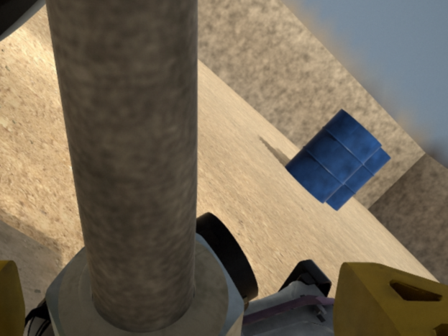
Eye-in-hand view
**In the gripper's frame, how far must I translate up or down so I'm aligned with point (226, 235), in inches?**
6.1 inches down.

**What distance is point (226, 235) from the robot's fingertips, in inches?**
9.6 inches.

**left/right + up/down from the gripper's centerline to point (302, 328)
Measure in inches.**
3.7 inches to the right / 12.2 inches down.

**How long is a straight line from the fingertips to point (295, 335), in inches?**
15.8 inches.

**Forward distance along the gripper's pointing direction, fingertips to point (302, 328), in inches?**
10.1 inches.

